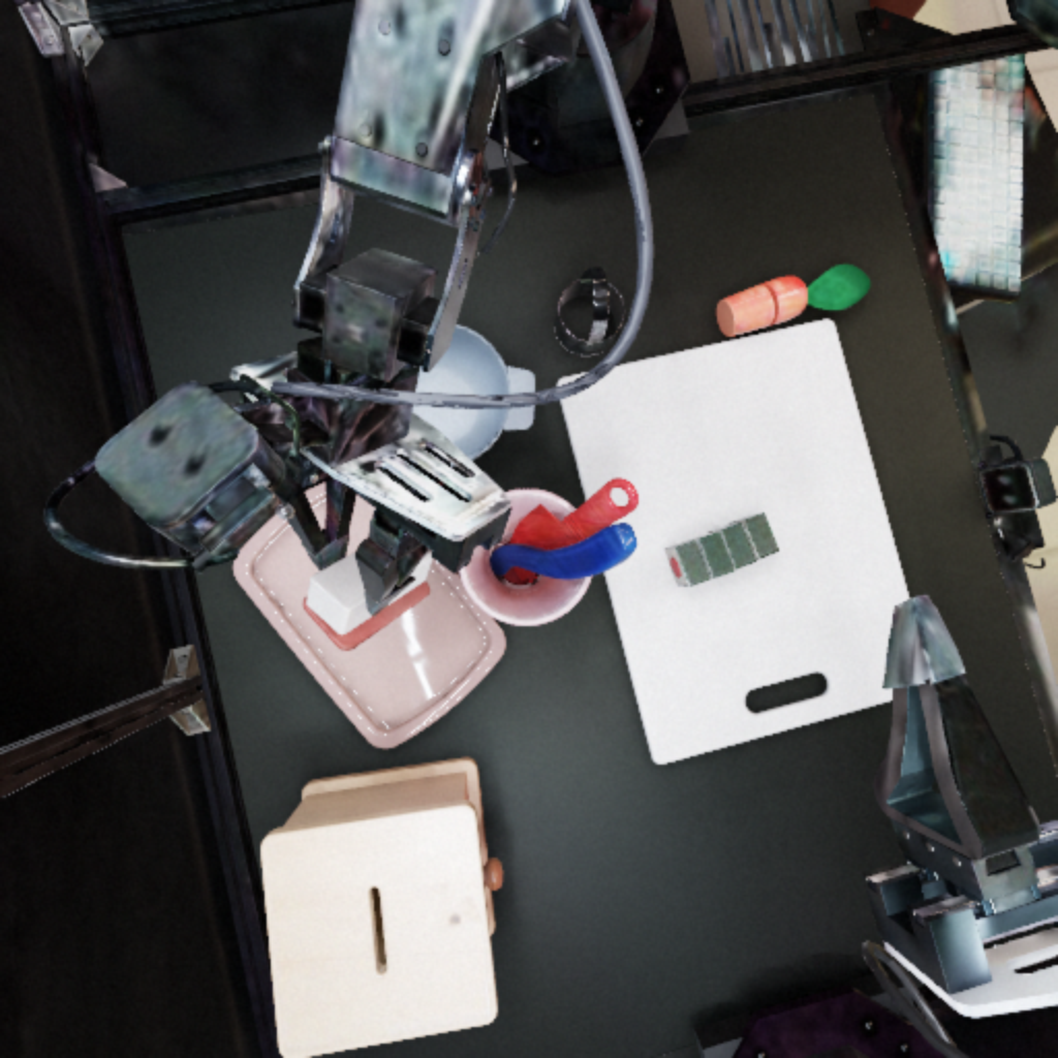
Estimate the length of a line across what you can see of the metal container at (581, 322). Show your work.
Real span ≈ 6.6 cm
Opposite edges: (562, 343), (615, 289)
Span in pixels = √((615 − 562)² + (343 − 289)²) = 76 px
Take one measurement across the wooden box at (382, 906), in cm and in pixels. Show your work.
Real span ≈ 15.4 cm
Opposite edges: (266, 924), (491, 891)
Span in pixels = √((491 − 266)² + (924 − 891)²) = 227 px
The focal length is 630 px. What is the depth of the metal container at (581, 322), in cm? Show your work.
Distance = focal length × real span ÷ span in pixels = 630 × 6.6 ÷ 76 = 54.7 cm
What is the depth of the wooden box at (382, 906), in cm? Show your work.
Distance = focal length × real span ÷ span in pixels = 630 × 15.4 ÷ 227 = 42.7 cm
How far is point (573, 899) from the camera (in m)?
0.55
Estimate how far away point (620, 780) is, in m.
0.56
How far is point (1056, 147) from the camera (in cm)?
71.8
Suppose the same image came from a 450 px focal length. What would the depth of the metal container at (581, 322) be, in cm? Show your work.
Distance = focal length × real span ÷ span in pixels = 450 × 6.6 ÷ 76 = 39.1 cm
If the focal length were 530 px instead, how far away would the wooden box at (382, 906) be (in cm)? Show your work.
Distance = focal length × real span ÷ span in pixels = 530 × 15.4 ÷ 227 = 36.0 cm
